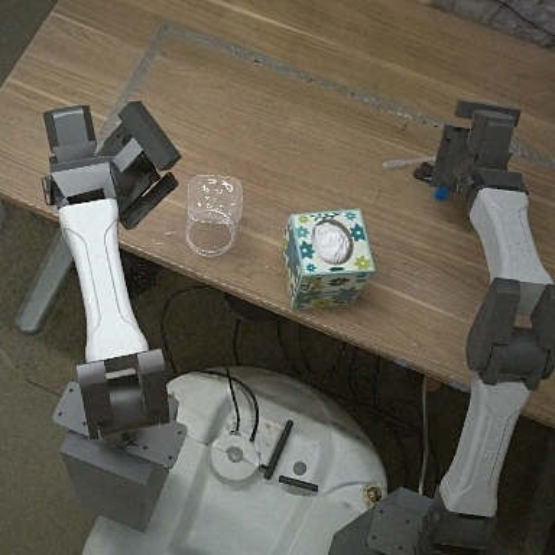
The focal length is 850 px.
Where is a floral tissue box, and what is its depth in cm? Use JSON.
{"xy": [311, 272], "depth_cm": 129.0}
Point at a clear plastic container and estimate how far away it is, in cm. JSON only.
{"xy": [218, 217], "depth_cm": 132.8}
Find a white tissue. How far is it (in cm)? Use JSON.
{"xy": [331, 242], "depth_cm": 130.4}
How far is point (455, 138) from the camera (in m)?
1.323
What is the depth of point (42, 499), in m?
2.098
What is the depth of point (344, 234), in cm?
131.8
